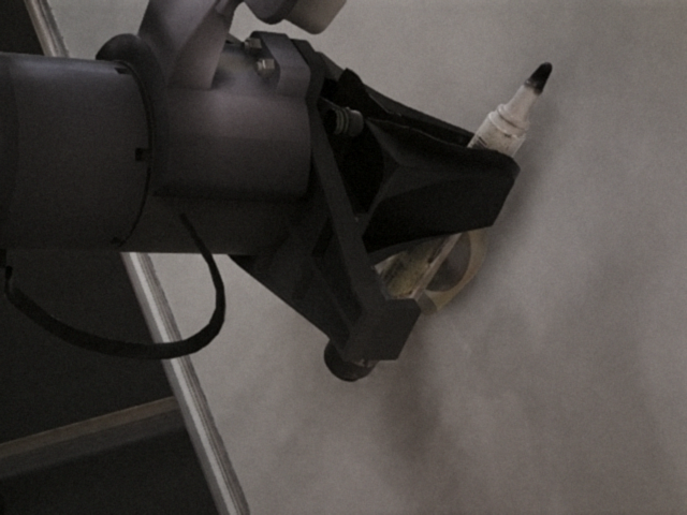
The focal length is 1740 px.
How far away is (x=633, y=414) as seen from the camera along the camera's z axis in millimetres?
551

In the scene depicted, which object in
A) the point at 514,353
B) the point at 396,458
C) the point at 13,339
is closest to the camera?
the point at 514,353

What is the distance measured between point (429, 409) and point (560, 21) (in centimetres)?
14.8

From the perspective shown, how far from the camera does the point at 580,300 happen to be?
1.900 feet

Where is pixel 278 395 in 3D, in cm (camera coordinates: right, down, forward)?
(-2.7, 5.7, 71.9)

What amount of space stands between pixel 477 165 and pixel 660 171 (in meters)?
0.059

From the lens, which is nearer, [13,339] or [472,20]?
[472,20]

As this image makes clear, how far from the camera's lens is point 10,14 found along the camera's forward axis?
203.5cm

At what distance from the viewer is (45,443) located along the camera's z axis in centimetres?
146.3

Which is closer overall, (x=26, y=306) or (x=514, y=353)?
(x=26, y=306)

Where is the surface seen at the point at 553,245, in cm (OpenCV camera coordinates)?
(7.2, -0.4, 59.4)

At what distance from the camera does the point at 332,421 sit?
26.97 inches

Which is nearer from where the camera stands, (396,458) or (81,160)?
(81,160)

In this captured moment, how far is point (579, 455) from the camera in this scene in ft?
1.867

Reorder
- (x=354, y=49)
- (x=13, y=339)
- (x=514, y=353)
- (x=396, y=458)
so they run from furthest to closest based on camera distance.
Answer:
(x=13, y=339) → (x=354, y=49) → (x=396, y=458) → (x=514, y=353)

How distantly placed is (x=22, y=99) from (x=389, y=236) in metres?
0.140

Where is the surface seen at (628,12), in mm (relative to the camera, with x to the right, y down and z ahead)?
(95, -82, 580)

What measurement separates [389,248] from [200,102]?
0.094m

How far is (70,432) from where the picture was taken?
1471 mm

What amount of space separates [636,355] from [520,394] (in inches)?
2.20

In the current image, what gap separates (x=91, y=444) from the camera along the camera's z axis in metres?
1.478

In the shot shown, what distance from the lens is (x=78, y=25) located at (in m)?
0.926

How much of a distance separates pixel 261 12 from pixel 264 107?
4.7cm
